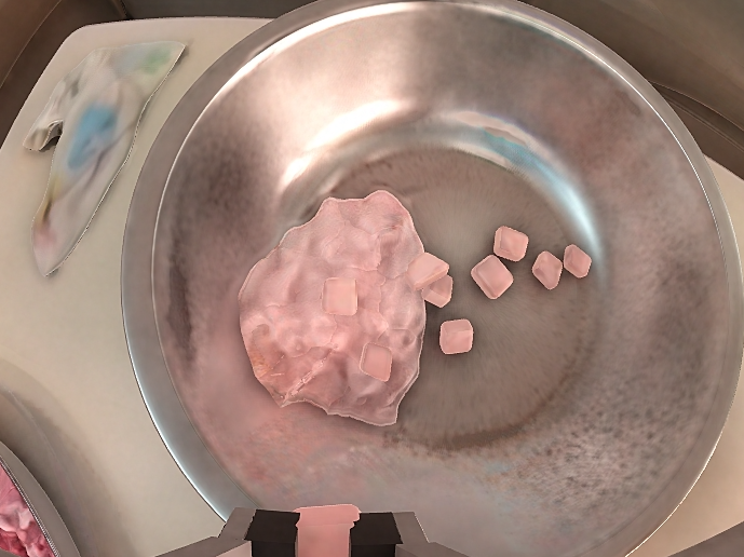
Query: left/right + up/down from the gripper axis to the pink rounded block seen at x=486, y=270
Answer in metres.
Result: Right: 0.082 metres; up: 0.078 metres.
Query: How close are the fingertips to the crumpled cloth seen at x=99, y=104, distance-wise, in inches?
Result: 11.6 inches.
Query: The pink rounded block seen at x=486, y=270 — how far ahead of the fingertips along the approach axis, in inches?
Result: 4.4 inches.
